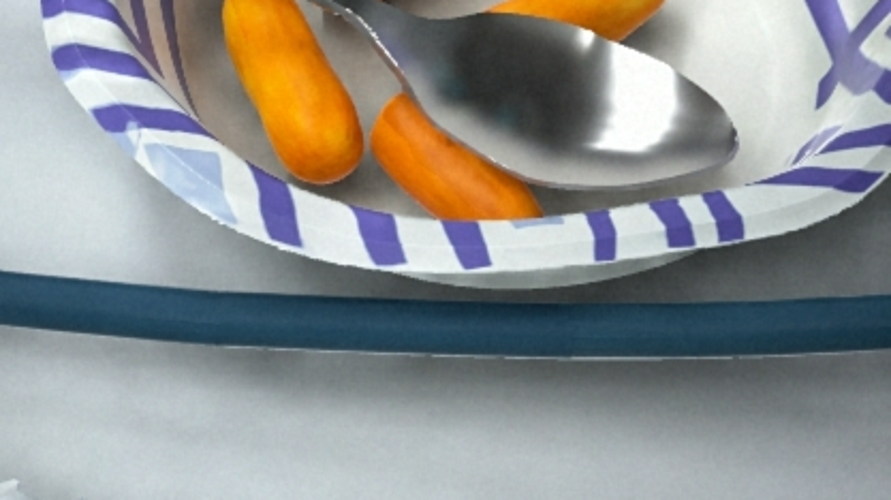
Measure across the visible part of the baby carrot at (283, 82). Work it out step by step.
Actual size ≈ 1.4 cm
Opposite edges: (250, 99), (329, 60)
Apparent size = √((329 − 250)² + (99 − 60)²) = 88 px
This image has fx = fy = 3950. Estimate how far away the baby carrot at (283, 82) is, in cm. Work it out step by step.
Depth = focal length × actual size ÷ apparent size = 3950 × 1.4 ÷ 88 = 62.8 cm
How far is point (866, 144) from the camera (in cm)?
60.4
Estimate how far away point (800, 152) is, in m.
0.65
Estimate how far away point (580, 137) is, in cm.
63.8
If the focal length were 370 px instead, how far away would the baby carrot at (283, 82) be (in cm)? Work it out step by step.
Depth = focal length × actual size ÷ apparent size = 370 × 1.4 ÷ 88 = 5.9 cm
